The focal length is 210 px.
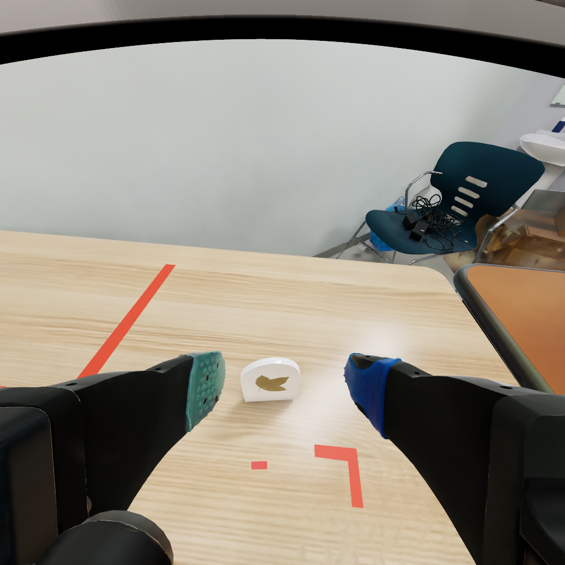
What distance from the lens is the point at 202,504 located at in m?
0.18

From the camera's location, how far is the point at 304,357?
283mm

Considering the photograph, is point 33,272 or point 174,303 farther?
point 33,272

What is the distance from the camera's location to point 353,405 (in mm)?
243

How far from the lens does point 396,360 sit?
84 mm

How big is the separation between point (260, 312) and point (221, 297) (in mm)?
73

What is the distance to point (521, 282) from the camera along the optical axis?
15.58 inches

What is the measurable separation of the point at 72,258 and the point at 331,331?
510 mm

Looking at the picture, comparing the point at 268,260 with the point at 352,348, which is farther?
the point at 268,260

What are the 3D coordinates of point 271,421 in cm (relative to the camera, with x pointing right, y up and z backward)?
(-1.2, -15.3, -22.9)

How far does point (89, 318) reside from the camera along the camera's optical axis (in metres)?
0.31

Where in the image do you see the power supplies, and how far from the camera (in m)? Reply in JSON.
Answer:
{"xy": [429, 222], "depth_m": 1.104}

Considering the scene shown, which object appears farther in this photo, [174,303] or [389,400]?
[174,303]

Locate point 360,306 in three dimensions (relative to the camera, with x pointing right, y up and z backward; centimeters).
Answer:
(13.0, -4.0, -35.0)

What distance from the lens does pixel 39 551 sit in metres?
0.03

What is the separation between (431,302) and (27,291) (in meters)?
0.68

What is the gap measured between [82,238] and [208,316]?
382 mm

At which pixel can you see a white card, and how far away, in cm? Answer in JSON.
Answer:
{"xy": [280, 386], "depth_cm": 21.7}

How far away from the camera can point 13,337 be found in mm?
287
